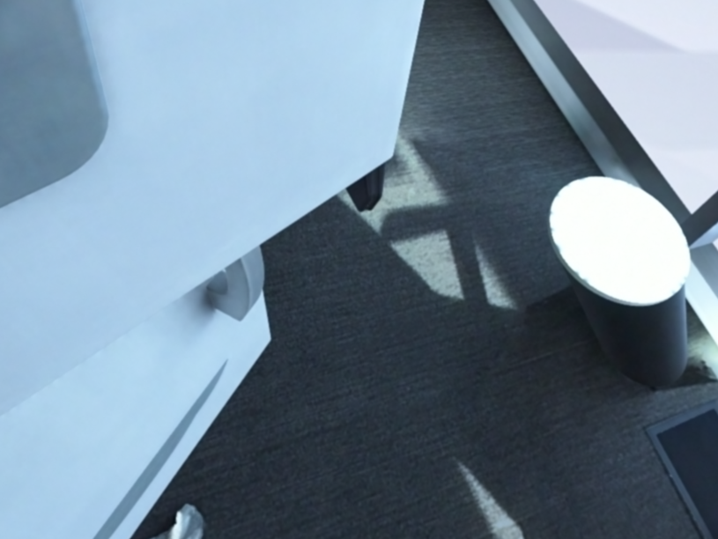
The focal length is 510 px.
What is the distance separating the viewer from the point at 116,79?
0.235 ft

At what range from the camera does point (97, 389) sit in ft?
0.75

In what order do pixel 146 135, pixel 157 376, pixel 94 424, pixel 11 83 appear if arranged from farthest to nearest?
pixel 157 376 > pixel 94 424 > pixel 146 135 > pixel 11 83

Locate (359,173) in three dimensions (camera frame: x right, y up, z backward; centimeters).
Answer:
(0.1, 2.8, -14.3)

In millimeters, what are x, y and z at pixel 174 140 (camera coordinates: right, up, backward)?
(-30, 22, -87)

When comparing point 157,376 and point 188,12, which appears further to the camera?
point 157,376

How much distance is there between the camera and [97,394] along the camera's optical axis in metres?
0.23

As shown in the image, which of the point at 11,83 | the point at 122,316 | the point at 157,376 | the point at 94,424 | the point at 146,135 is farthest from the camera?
the point at 157,376

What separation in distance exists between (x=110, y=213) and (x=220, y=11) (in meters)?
0.04

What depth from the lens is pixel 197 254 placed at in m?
0.12

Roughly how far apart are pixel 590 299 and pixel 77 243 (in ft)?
2.93

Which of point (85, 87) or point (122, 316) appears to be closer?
point (85, 87)

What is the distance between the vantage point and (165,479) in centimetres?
36.6

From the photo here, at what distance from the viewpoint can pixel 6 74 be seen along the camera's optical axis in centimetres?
6.1

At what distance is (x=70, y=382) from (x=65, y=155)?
0.523ft

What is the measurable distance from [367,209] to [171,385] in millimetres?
167

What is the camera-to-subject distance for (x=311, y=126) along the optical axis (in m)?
0.11

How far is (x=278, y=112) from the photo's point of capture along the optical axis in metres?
0.10

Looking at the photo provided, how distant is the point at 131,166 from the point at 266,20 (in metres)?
0.03

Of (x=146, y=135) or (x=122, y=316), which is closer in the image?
(x=146, y=135)

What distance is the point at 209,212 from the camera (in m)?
0.11

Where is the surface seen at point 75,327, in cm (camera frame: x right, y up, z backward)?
(-5.2, -1.0, -10.6)

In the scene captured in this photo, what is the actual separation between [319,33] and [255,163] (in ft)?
0.10
